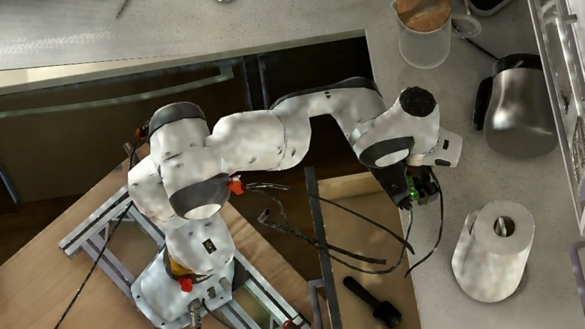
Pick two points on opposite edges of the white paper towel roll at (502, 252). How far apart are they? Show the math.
Actual span ≈ 13.8 cm
Edges: (459, 238), (526, 261)
Span in pixels = √((526 − 459)² + (261 − 238)²) = 71 px
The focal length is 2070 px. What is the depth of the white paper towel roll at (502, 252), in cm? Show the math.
Distance = focal length × actual span / span in pixels = 2070 × 13.8 / 71 = 402.3 cm
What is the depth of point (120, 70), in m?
4.429
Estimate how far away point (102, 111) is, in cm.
463.9
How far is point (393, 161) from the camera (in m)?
3.927
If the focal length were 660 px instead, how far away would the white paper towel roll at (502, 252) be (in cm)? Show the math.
Distance = focal length × actual span / span in pixels = 660 × 13.8 / 71 = 128.3 cm
